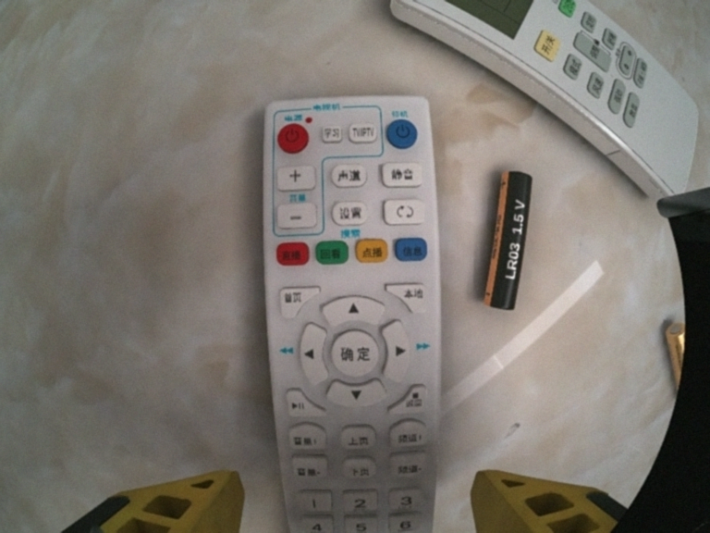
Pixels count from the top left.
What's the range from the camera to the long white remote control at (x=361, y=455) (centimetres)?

Roughly 9.3 cm.

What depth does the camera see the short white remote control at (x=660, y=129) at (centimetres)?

Roughly 9.0 cm.

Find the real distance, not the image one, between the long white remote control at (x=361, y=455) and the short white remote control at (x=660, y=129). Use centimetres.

Roughly 15.3 cm.

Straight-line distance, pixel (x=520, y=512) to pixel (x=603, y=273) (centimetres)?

Roughly 9.1 cm.

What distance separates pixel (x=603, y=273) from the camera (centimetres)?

Roughly 11.1 cm.

